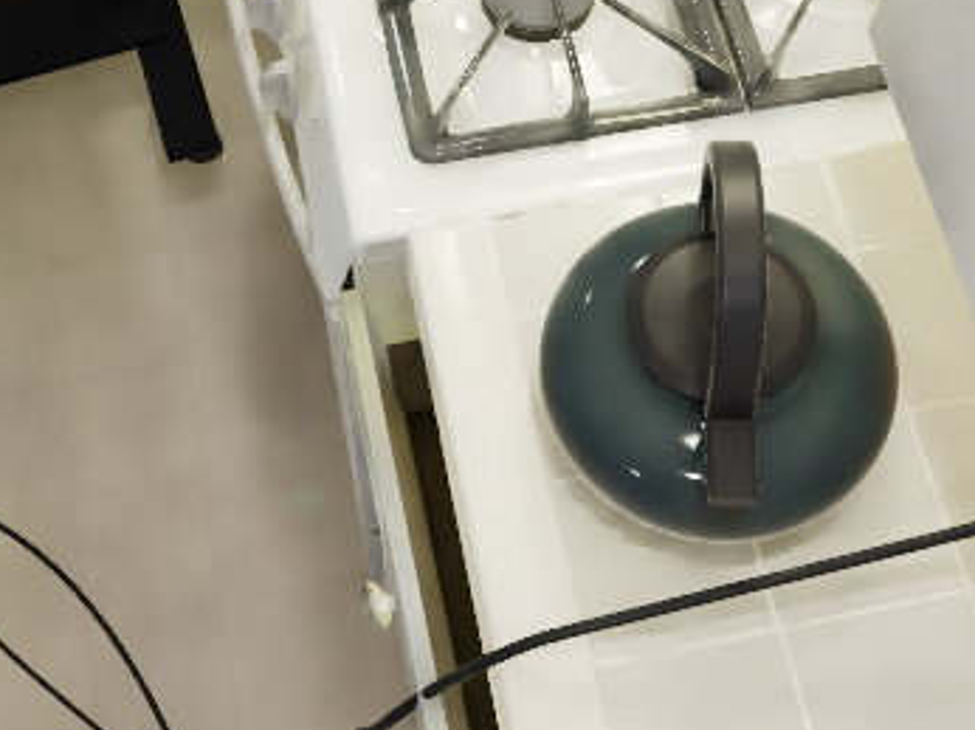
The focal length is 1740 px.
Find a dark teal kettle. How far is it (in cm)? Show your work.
Pixel: (711, 491)
Edges: (604, 234), (831, 509)
Size in the image = √((831 - 604)² + (509 - 234)²) = 357 px
Physical size ≈ 20.2 cm
Distance from the camera = focal length × physical size / size in the image = 1740 × 20.2 / 357 = 98.5 cm
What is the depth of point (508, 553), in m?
1.020
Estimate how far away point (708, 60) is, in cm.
116.1
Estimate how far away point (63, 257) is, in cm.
218.3
